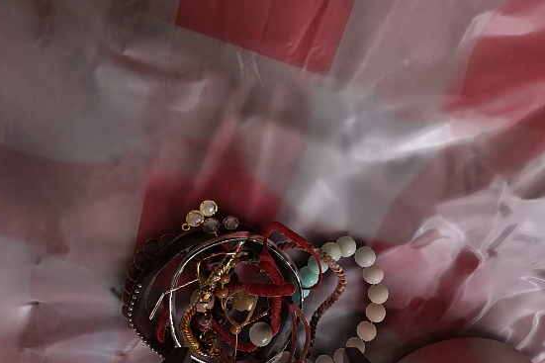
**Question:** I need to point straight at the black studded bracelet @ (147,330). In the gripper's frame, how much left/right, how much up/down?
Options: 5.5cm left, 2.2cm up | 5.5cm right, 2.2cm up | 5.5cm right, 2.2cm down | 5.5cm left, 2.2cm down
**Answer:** 5.5cm left, 2.2cm down

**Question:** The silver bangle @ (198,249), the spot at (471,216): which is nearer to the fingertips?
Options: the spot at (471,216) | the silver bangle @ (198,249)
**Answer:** the silver bangle @ (198,249)

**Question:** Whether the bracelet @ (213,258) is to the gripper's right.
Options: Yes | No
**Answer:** No

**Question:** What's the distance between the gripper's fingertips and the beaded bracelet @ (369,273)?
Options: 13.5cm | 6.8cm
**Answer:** 6.8cm

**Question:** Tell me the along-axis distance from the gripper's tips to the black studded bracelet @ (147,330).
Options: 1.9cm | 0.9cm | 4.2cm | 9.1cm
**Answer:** 4.2cm

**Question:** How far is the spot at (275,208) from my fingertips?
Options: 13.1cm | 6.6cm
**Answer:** 6.6cm

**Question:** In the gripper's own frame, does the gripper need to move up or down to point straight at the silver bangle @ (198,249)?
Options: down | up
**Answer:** up

